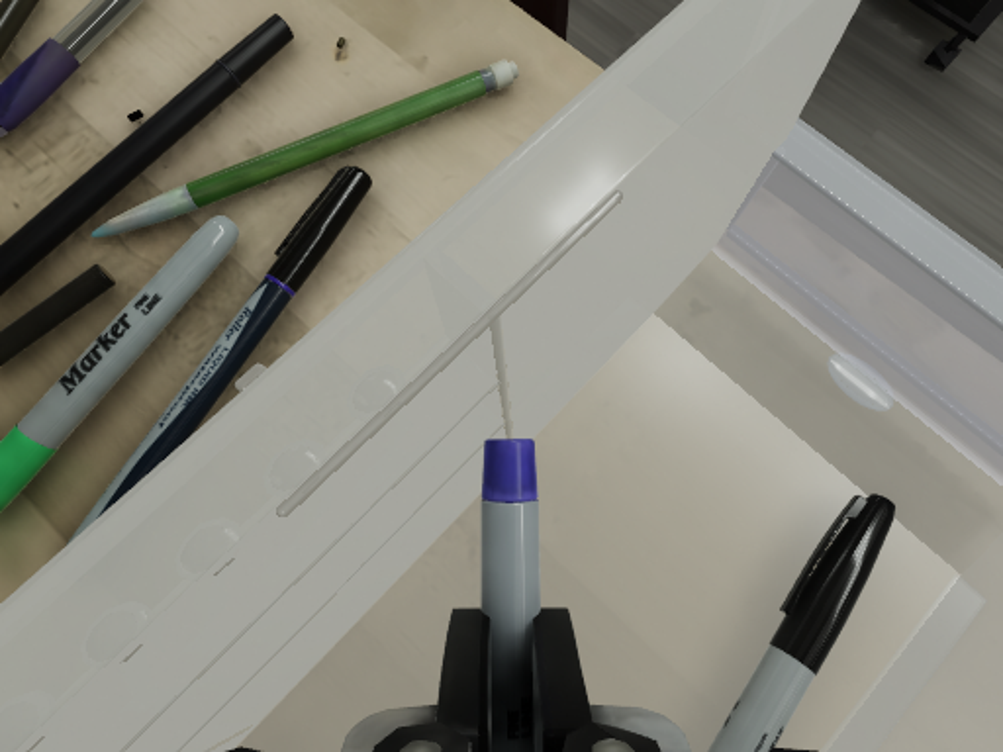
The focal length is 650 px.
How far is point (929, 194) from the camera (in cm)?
124.7
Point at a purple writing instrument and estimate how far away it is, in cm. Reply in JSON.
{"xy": [91, 24], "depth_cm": 22.6}
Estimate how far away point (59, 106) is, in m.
0.229
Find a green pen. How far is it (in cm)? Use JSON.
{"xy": [281, 155], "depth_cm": 21.3}
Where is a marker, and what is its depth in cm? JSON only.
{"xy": [126, 347], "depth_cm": 19.5}
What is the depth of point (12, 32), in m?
0.232
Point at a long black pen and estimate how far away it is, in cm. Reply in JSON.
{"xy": [20, 247], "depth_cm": 20.3}
